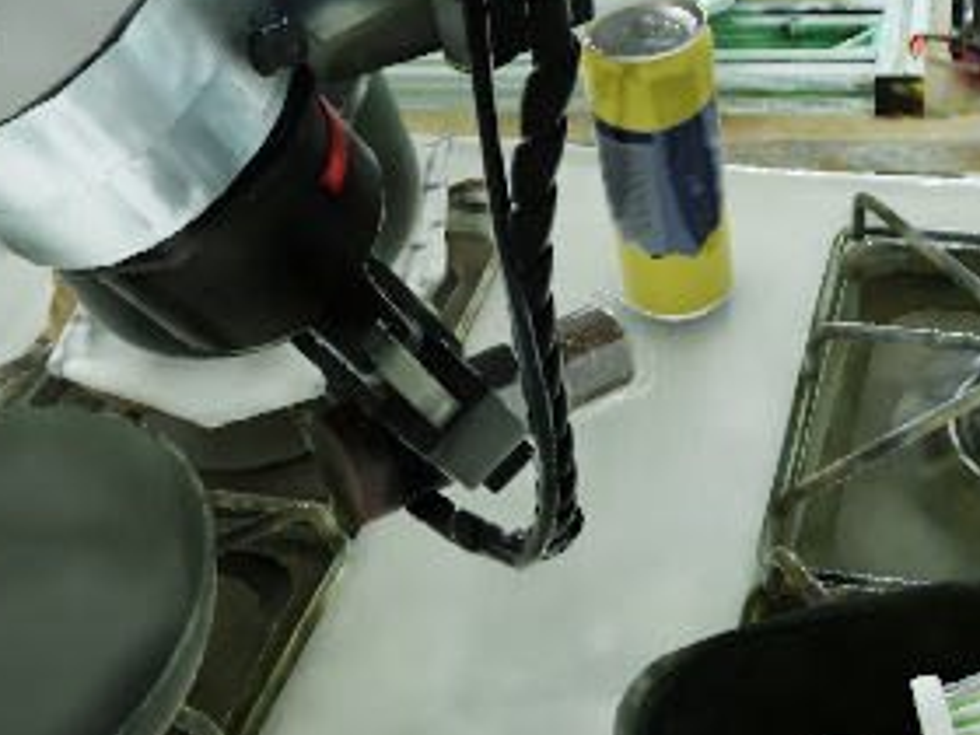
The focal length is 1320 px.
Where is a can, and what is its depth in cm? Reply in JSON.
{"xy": [635, 120], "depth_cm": 55.6}
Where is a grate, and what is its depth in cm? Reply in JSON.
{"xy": [327, 593], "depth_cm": 53.9}
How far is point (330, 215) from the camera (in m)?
0.338
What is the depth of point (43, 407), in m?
0.520
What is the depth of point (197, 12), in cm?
28.4
